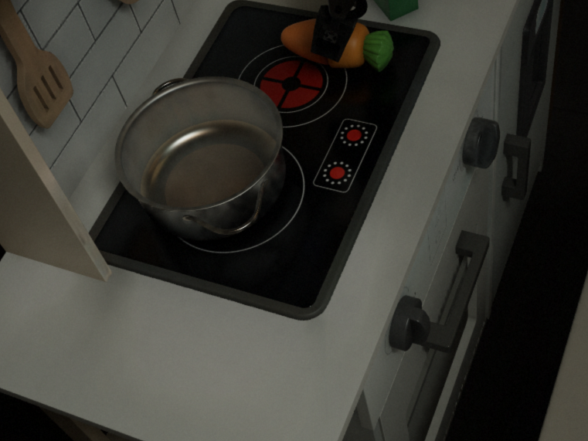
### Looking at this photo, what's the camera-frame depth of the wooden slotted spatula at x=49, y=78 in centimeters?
61.3 centimetres

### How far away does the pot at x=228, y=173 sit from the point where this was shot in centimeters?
68.5 centimetres

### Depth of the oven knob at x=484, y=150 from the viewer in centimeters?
74.4 centimetres

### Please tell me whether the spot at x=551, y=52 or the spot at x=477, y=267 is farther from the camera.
the spot at x=551, y=52

